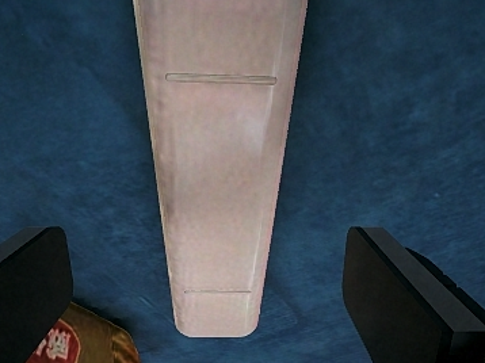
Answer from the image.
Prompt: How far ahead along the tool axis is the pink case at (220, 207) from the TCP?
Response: About 34 millimetres.

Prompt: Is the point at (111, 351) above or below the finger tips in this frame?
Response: Below.

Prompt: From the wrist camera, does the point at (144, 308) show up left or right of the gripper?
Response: Left.

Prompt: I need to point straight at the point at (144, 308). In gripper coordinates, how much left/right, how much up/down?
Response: 48 millimetres to the left and 85 millimetres down.

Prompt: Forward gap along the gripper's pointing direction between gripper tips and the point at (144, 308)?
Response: About 92 millimetres.

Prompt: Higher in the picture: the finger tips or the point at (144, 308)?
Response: The finger tips.

